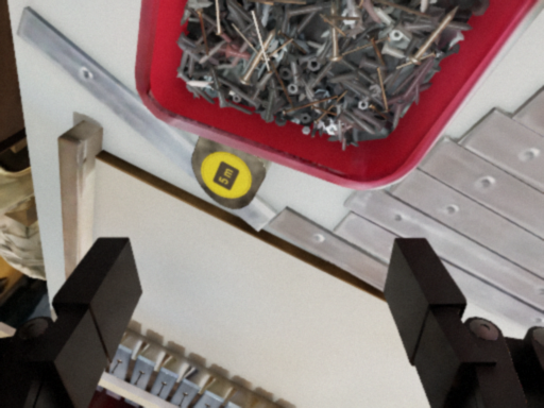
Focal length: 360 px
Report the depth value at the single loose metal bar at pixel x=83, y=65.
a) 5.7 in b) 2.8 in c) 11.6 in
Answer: c)
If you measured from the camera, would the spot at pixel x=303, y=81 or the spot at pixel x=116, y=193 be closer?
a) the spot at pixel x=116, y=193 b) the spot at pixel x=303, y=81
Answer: b)
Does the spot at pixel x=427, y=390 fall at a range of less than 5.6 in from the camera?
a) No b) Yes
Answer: b)
